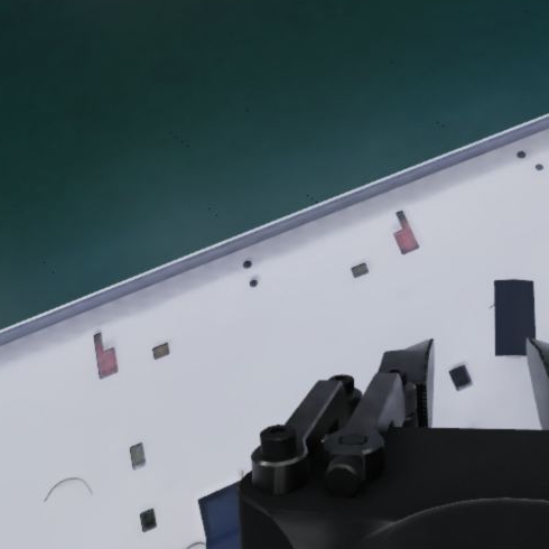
> Should the end effector go left or right so it's aligned with point (243, 120)?
That's left.
> how far left right up down to get on point (21, 444)
Adjust 173 mm to the left and 49 mm down.
> fingertips to point (463, 177), forward component along the gripper's axis only?
Roughly 83 mm.
> How far off is point (21, 444) from whoever took this picture?
Around 274 mm.
> Give the along-axis distance from the fingertip plane to point (243, 120).
Roughly 230 mm ahead of the tips.
